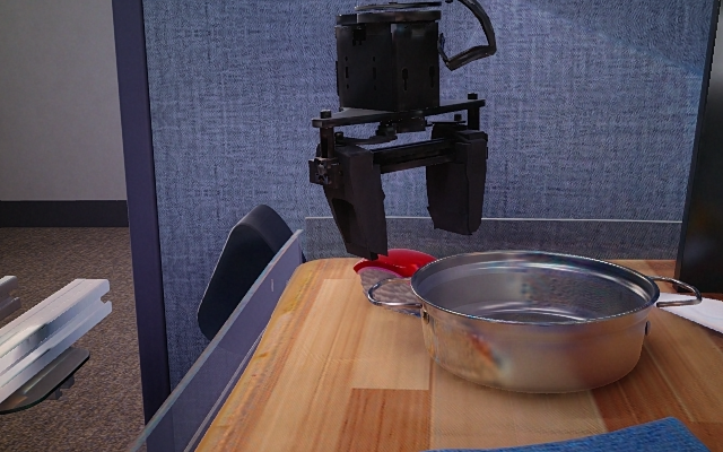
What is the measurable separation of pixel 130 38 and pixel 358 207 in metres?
0.228

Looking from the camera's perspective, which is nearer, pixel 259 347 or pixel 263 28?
pixel 259 347

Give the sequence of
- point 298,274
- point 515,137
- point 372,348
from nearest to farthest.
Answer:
point 372,348
point 298,274
point 515,137

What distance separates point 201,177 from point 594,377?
295 millimetres

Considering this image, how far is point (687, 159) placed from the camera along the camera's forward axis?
466 mm

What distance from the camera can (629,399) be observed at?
278 millimetres

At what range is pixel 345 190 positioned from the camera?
33.5 centimetres

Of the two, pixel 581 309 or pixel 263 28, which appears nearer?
pixel 581 309

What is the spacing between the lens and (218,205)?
0.494m

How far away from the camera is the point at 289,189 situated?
48.9cm

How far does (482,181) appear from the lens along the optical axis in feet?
1.245

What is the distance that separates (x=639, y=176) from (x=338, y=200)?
21.7 centimetres

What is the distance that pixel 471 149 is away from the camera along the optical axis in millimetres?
370

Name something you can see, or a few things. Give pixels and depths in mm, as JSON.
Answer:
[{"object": "silver metal pot", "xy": [485, 340], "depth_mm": 282}]

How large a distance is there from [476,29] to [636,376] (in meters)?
0.244

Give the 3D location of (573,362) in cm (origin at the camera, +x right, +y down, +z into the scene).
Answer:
(7.6, 4.9, 27.7)

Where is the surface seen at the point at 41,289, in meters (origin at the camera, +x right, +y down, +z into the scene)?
(-0.878, 0.175, 2.110)

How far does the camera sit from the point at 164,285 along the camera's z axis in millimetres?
507
